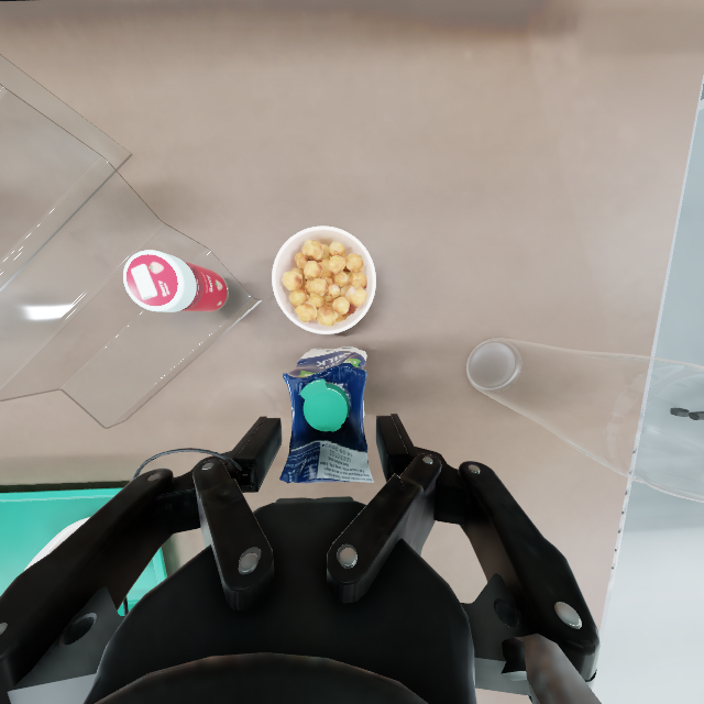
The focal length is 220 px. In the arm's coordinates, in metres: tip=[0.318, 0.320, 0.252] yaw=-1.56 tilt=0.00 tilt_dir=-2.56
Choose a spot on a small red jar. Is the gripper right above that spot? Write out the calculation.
Small red jar: at (212, 292)
Going straight down, the gripper lands at: (338, 369)
Error right in the picture ≈ -0.136 m
Error up in the picture ≈ 0.107 m
Picture right, in the arm's axes = (cos(yaw), sin(yaw)) = (cos(-1.56), sin(-1.56)) = (0.011, -1.000)
Picture up, in the arm's axes = (-sin(yaw), cos(yaw)) = (1.000, 0.011)
Move = error right × picture right + error up × picture up = -0.136 × (0.011, -1.000) + 0.107 × (1.000, 0.011) = (0.106, 0.137) m
Goal = tip + move = (0.318, 0.320) + (0.106, 0.137) = (0.424, 0.457) m
Length of the move = √(0.106² + 0.137²) = 0.173 m
Lined up (within 0.02 m)? 0.173 ≥ 0.02, so no
